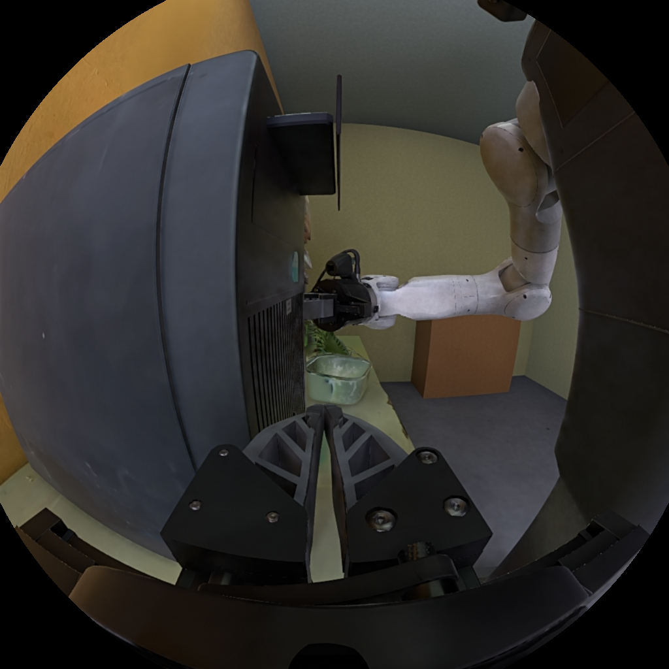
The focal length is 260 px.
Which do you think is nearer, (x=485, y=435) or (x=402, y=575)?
(x=402, y=575)

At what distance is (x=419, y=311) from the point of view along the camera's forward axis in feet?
1.47

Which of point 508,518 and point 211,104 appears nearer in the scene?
point 211,104

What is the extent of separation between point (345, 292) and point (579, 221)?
30.2 centimetres

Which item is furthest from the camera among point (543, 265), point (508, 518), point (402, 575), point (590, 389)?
point (508, 518)

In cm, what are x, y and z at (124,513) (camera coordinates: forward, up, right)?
(13.0, -15.4, -18.1)

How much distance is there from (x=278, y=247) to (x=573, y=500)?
28.8cm

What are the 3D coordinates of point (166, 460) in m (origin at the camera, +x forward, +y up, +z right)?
(0.108, -0.068, -0.091)

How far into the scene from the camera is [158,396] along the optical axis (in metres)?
0.10

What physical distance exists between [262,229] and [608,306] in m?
0.21

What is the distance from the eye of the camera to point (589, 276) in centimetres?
11.3

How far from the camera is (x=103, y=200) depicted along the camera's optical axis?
8.0 cm

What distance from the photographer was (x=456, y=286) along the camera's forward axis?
433 millimetres

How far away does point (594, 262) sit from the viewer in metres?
0.10

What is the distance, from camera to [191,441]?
106mm

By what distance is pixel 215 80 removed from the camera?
0.07 m

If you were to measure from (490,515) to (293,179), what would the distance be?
141.9 cm
